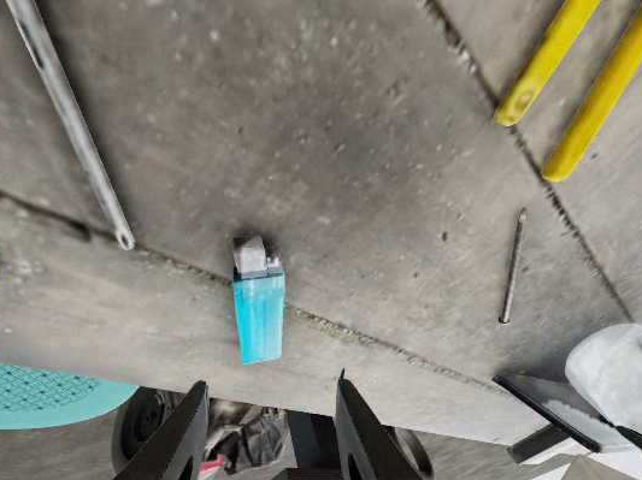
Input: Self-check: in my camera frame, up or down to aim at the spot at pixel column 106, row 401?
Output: down
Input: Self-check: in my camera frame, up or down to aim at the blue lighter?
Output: up
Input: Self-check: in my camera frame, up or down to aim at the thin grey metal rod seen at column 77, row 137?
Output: up
